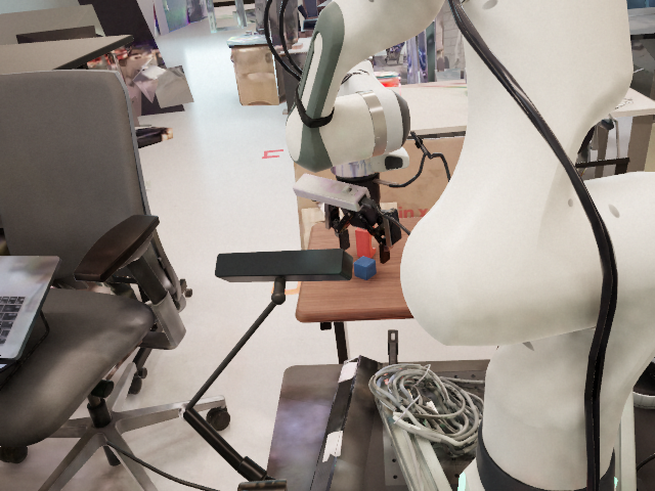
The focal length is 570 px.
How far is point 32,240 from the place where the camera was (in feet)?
5.015

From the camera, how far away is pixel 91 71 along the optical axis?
1347 millimetres

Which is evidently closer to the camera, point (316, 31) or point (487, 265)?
point (487, 265)

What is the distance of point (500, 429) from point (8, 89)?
4.599ft

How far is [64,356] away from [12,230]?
1.436 feet

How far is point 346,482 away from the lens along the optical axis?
28.31 inches

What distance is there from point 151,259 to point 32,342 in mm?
332

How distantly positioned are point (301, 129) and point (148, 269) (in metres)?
0.678

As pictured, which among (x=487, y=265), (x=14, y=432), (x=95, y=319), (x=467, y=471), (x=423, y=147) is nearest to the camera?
(x=487, y=265)

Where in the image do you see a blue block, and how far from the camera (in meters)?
(360, 269), 1.055 meters

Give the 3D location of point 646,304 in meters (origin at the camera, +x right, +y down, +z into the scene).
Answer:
(0.220, 0.041, 0.394)

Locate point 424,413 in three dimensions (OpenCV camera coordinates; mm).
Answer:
(124, 217, 735)

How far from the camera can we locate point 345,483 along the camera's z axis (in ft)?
2.353

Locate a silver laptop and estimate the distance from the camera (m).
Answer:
(17,322), 1.168 m

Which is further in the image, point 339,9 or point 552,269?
point 339,9

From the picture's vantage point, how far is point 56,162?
4.713ft

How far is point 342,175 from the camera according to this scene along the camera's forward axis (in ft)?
3.067

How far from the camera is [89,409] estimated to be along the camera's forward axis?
1567 millimetres

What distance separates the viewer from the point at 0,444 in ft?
3.731
